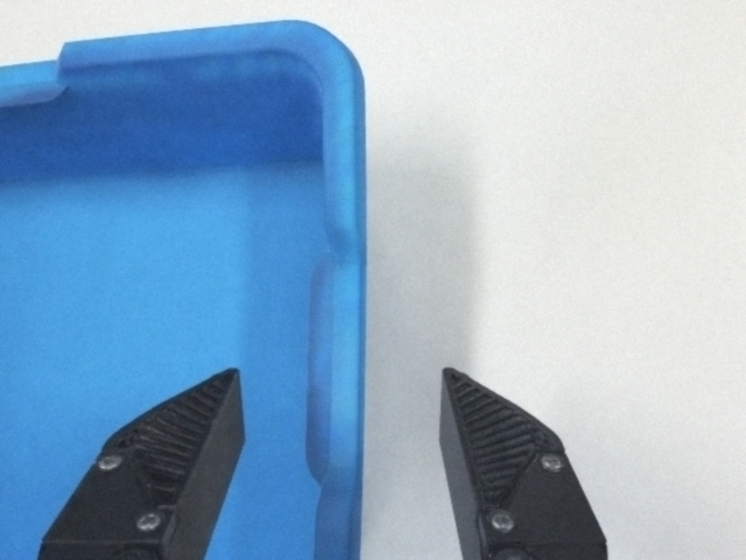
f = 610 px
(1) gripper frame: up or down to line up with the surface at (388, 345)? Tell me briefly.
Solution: It's down.
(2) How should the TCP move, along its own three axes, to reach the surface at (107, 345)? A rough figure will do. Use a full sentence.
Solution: Move 12 cm to the left, 3 cm down and 10 cm forward.
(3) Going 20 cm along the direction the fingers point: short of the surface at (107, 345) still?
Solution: no
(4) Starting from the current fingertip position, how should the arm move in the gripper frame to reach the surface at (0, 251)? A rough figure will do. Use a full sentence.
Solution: My fingers reach the surface at (0, 251) once I move 18 cm to the left, 0 cm up and 13 cm forward.
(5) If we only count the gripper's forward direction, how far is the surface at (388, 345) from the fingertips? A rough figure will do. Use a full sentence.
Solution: Moving straight along its axis, the tool tip reaches the level of the surface at (388, 345) after 7 cm.
